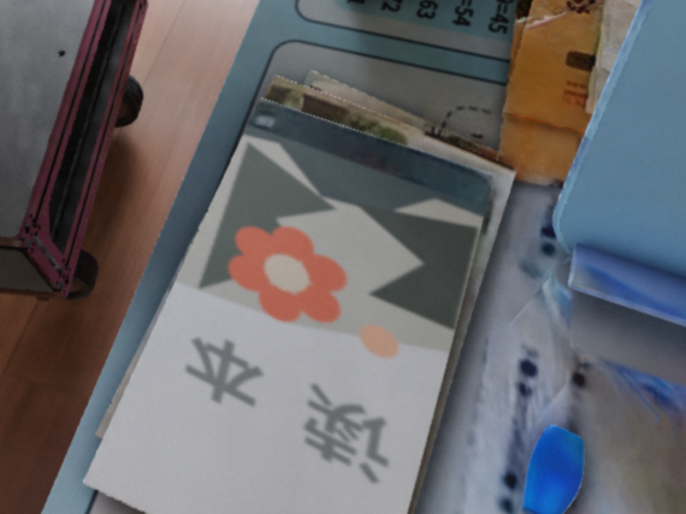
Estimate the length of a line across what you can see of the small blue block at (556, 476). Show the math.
Real span ≈ 2.6 cm
Opposite edges: (527, 469), (581, 482)
Span in pixels = sqrt((581 - 527)^2 + (482 - 469)^2) = 56 px
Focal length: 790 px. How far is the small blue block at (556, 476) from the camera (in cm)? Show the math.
Depth = focal length * real span / span in pixels = 790 * 2.6 / 56 = 36.7 cm
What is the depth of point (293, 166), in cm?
48.5
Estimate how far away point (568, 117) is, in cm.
51.1
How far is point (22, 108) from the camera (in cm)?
96.5
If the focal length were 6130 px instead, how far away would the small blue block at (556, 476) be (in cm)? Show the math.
Depth = focal length * real span / span in pixels = 6130 * 2.6 / 56 = 284.6 cm
